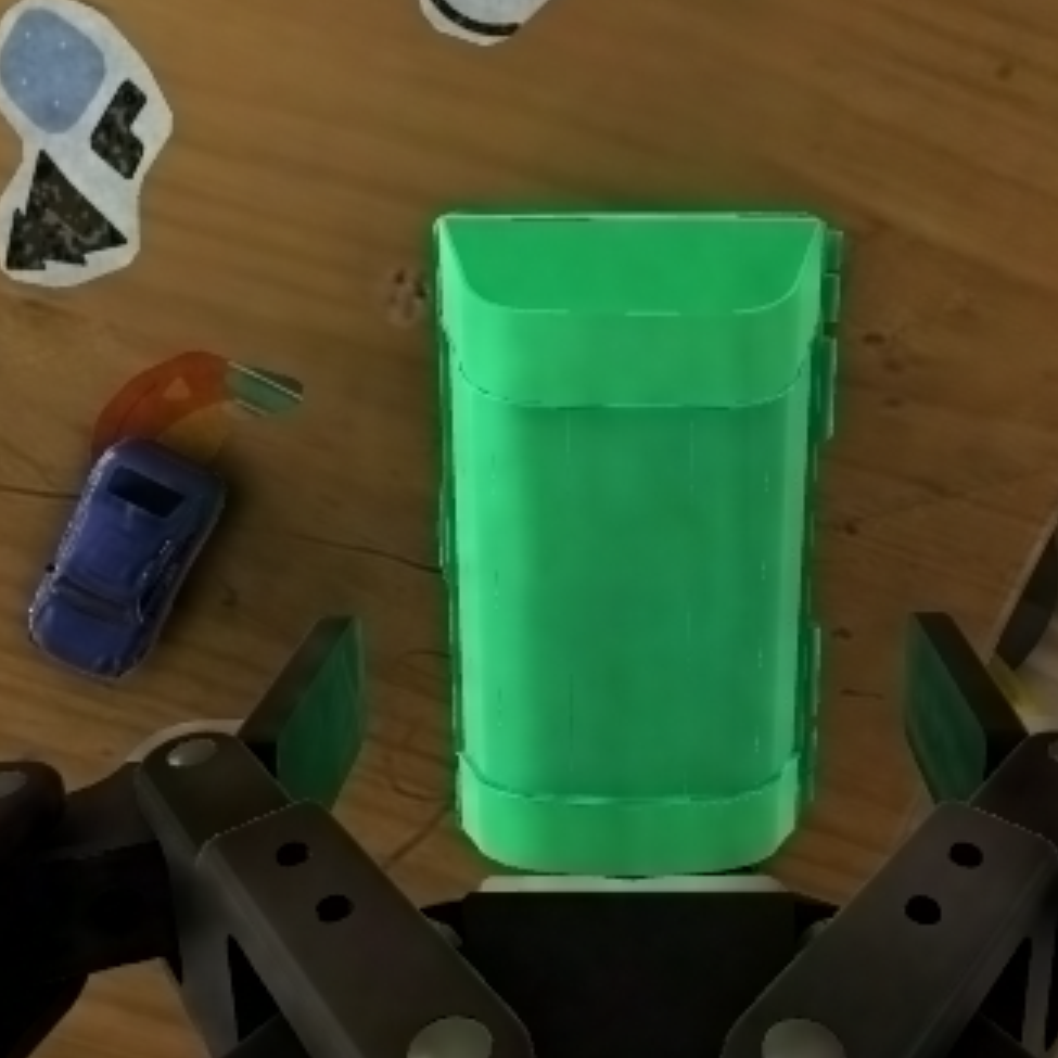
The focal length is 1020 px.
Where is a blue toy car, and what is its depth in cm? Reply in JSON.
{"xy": [144, 551], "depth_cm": 26.4}
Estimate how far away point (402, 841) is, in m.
0.310
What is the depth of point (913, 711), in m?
0.157
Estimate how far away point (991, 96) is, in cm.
26.1
